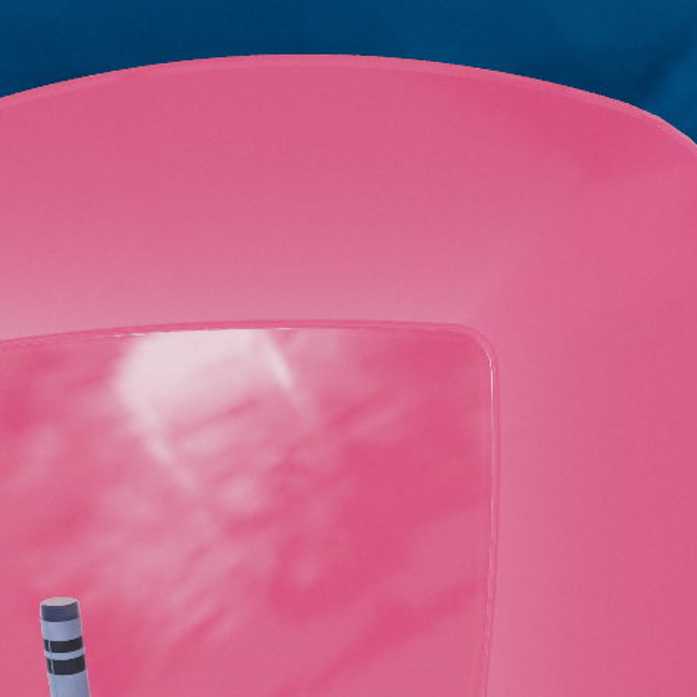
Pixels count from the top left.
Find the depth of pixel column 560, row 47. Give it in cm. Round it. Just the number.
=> 8
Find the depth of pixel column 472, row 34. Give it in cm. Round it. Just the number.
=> 8
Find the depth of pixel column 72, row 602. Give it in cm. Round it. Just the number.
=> 8
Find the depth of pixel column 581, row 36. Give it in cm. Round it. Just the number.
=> 7
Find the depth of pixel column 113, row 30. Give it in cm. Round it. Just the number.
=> 7
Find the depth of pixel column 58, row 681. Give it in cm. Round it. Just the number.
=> 7
